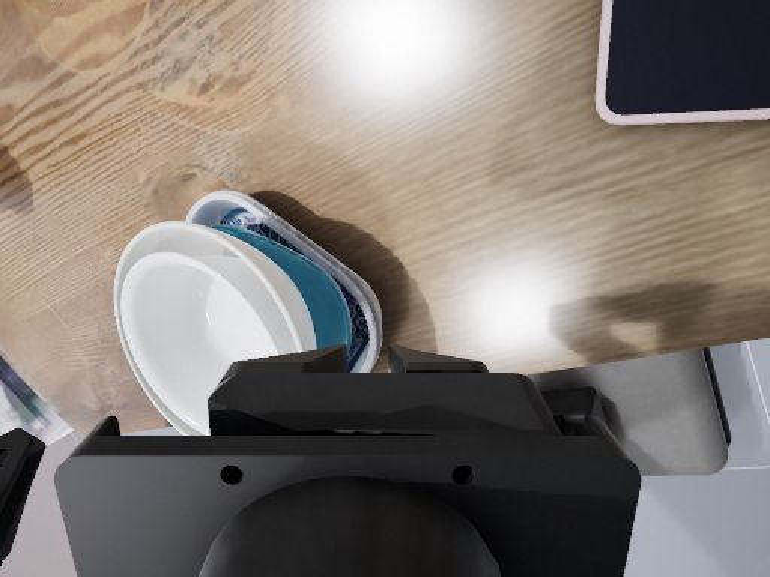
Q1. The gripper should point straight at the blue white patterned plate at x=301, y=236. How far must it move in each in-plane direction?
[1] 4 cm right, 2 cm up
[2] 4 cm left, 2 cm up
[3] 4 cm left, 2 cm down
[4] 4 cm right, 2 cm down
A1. [2]

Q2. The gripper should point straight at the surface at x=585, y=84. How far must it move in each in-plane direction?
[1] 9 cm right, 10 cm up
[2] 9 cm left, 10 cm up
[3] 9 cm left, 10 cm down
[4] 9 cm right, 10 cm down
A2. [1]

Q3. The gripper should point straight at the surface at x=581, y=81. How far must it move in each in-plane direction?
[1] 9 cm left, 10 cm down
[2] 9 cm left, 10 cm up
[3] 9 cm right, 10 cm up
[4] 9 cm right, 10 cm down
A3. [3]

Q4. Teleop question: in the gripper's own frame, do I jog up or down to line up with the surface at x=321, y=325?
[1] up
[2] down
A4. [2]

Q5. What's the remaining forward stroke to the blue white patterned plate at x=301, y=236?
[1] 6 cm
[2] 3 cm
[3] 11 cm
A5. [3]

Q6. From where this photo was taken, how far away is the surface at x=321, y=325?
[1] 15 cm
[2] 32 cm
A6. [2]

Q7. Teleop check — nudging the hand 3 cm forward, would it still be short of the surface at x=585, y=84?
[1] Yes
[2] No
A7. [1]

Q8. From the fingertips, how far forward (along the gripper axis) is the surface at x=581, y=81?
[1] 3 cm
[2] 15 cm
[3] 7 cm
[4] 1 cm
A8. [3]

